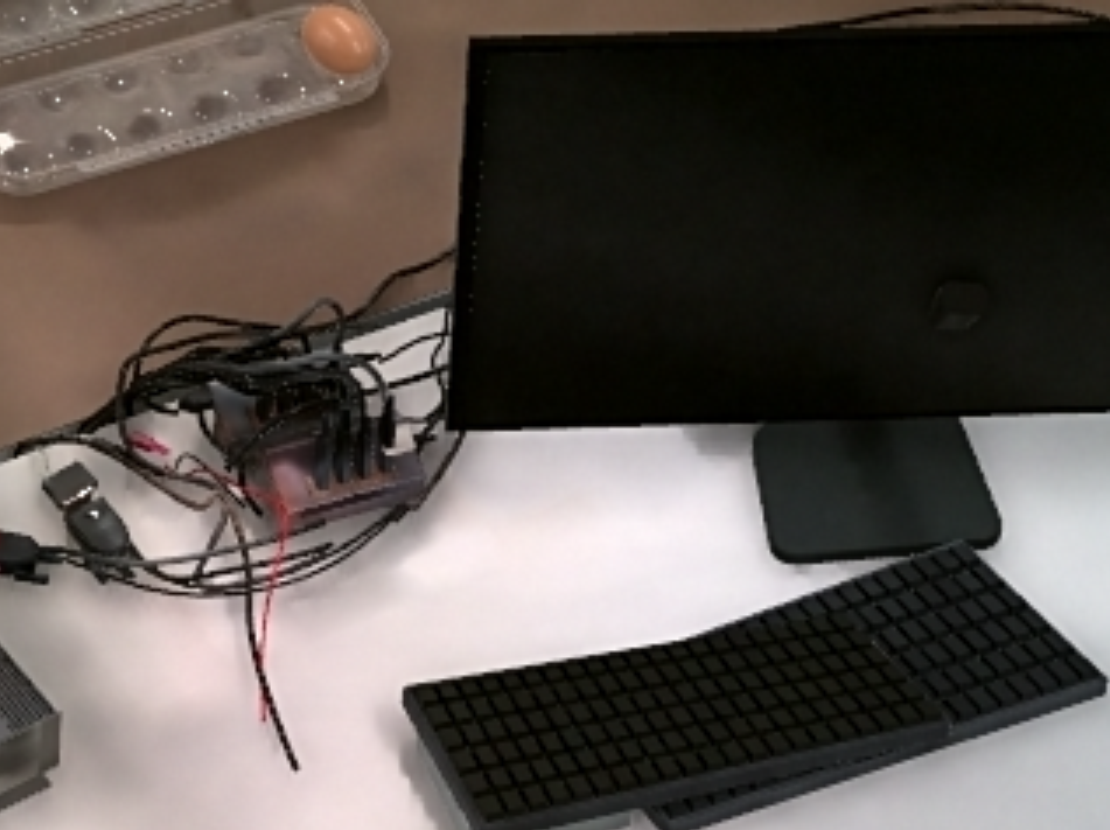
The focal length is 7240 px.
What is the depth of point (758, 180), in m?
4.335
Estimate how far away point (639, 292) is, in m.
4.398
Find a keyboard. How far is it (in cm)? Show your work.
Position in the image: (526, 726)
Opposite edges: (434, 766), (917, 685)
Size in pixels = √((917 - 434)² + (766 - 685)²) = 490 px
True size ≈ 31.0 cm
Distance = focal length × true size / size in pixels = 7240 × 31.0 / 490 = 458.0 cm
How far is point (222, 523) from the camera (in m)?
4.568
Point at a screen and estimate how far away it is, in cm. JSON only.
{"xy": [950, 243], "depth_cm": 439.2}
